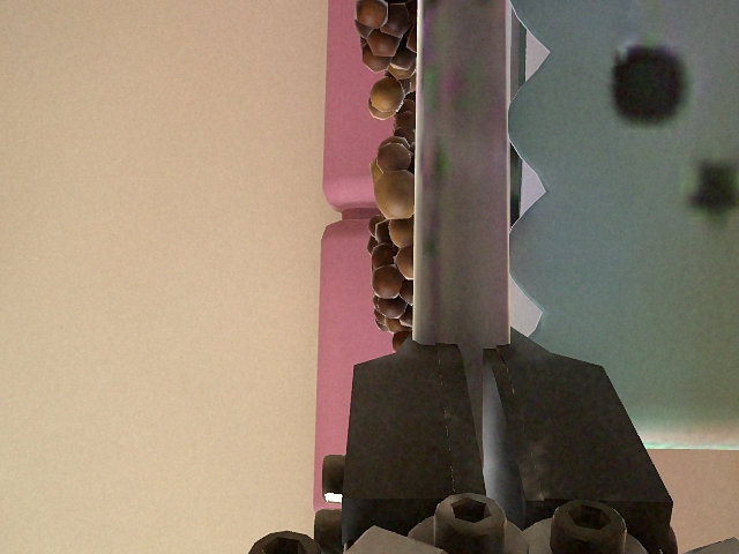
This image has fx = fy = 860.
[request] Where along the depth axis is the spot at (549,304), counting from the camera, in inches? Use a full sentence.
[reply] Along the camera's viewing axis, the spot at (549,304) is 5.8 in out.
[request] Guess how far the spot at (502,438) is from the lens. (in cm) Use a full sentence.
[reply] Along the camera's viewing axis, the spot at (502,438) is 8.6 cm out.
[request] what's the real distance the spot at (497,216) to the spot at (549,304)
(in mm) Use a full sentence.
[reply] The spot at (497,216) and the spot at (549,304) are 44 mm apart.
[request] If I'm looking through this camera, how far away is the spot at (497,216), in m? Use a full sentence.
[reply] Seen from the camera, the spot at (497,216) lies at a depth of 0.108 m.
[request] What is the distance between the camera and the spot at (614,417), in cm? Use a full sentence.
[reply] From the lens, the spot at (614,417) is about 8.5 cm away.
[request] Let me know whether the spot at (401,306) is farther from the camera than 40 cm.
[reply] No.
